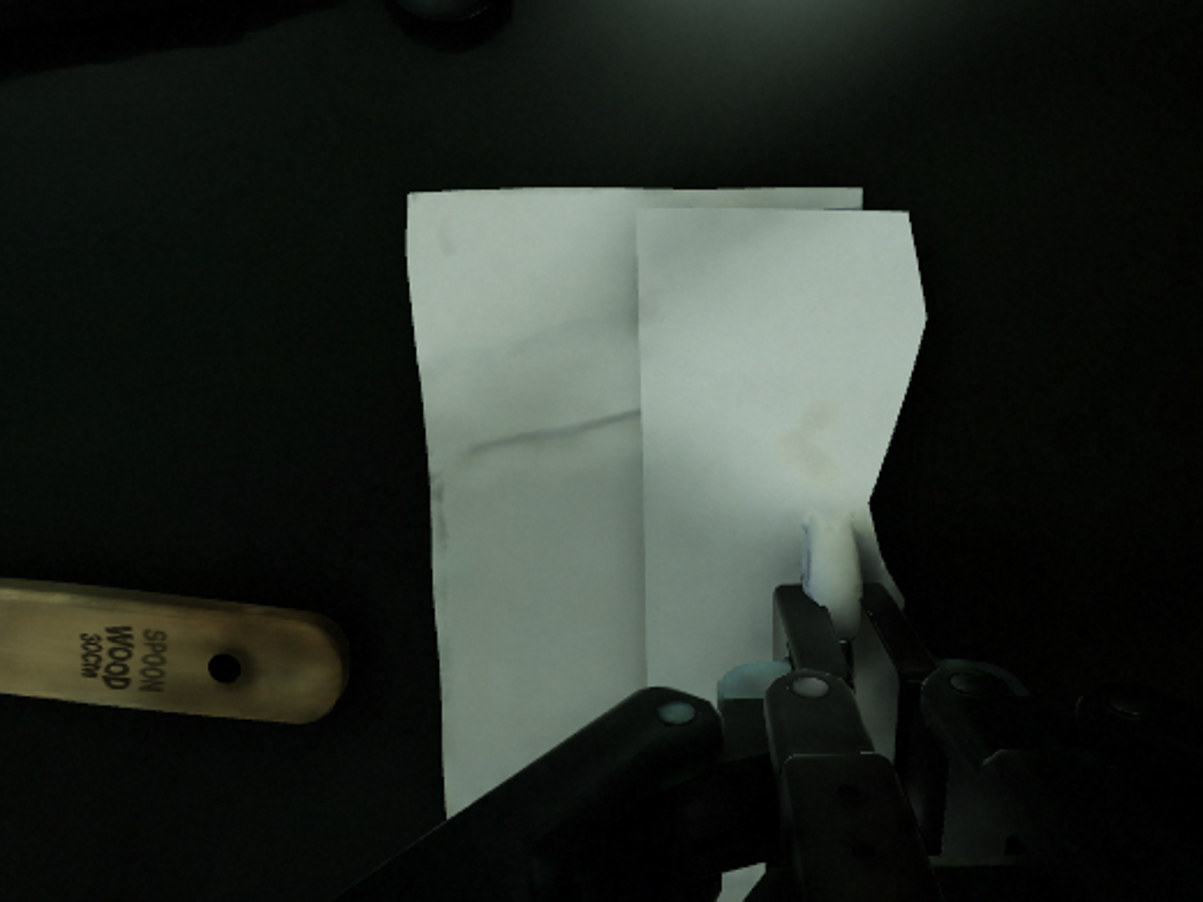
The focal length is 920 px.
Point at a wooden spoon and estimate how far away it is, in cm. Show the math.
Location: (86, 651)
Edges: (119, 707), (132, 589)
Size in the image = √((132 − 119)² + (707 − 589)²) = 119 px
Actual size ≈ 2.3 cm
Distance = focal length × actual size / size in the image = 920 × 2.3 / 119 = 17.8 cm
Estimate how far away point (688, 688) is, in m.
0.18
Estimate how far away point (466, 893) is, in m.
0.09
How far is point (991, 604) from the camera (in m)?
0.18
